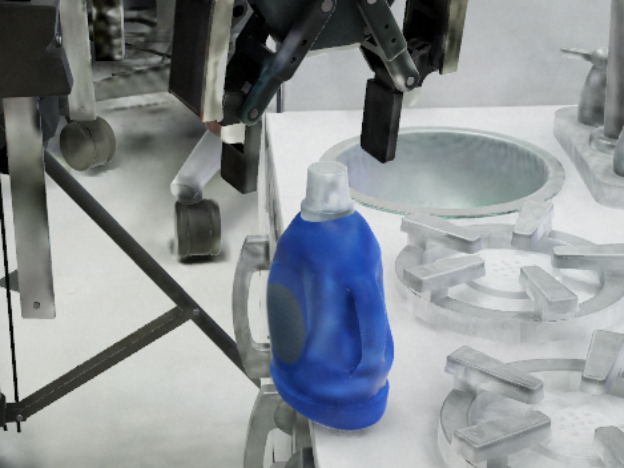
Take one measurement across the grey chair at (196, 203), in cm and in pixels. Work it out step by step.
True span ≈ 14.2 cm
Edges: (196, 146), (196, 255)
Span in the image = 255 − 146 = 109 px
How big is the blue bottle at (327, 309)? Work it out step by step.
True span ≈ 10.2 cm
Edges: (322, 222), (336, 429)
Span in the image = √((336 − 322)² + (429 − 222)²) = 207 px
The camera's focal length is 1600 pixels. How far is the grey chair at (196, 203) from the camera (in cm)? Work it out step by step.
Distance from the camera = focal length × true span / span in the image = 1600 × 14.2 / 109 = 208.4 cm
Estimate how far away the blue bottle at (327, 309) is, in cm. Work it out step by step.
Distance from the camera = focal length × true span / span in the image = 1600 × 10.2 / 207 = 78.8 cm
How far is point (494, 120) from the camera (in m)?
1.178
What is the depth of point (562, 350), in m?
0.842
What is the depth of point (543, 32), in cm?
118.7
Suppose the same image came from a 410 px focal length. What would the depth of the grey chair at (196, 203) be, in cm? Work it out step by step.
Distance from the camera = focal length × true span / span in the image = 410 × 14.2 / 109 = 53.4 cm
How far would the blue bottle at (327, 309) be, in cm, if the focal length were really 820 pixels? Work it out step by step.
Distance from the camera = focal length × true span / span in the image = 820 × 10.2 / 207 = 40.4 cm
